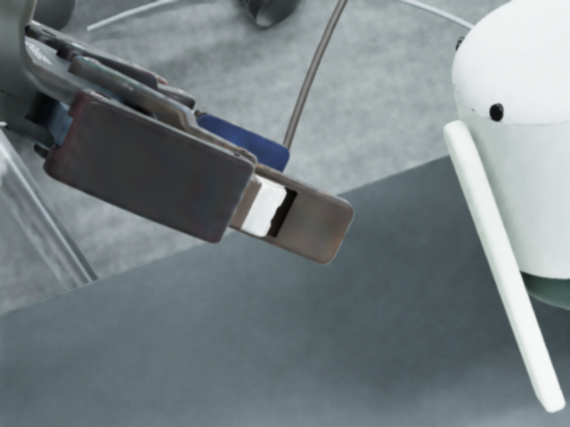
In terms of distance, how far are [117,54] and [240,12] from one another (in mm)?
121

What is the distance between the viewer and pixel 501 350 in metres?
0.913

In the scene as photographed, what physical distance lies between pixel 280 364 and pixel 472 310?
0.091 m

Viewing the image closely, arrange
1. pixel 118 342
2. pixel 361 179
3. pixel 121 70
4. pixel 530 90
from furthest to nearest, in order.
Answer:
pixel 361 179 > pixel 118 342 > pixel 530 90 > pixel 121 70

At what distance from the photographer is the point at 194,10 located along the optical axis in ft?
6.111

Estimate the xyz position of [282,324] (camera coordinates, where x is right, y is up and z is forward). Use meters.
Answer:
(-0.001, -0.051, 0.924)

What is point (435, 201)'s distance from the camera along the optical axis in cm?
94.6

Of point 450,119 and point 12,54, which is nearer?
point 12,54

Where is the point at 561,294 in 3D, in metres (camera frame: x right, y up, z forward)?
(0.106, -0.031, 0.775)

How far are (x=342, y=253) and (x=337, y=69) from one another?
903 mm

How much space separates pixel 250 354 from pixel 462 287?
0.336 ft

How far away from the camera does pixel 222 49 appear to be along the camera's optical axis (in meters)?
1.843

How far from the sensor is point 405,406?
904mm

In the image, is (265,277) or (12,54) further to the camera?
(265,277)

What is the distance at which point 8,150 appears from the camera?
65.77 inches

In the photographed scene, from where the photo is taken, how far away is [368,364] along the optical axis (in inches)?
35.98

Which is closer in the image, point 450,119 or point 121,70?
point 121,70

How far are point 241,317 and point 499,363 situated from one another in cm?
12.0

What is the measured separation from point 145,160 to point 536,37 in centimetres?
21.5

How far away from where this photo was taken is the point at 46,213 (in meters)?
1.656

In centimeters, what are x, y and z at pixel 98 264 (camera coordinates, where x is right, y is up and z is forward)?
(-16.3, -4.5, 175.7)

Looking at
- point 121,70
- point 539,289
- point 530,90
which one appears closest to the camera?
point 121,70

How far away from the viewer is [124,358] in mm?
921
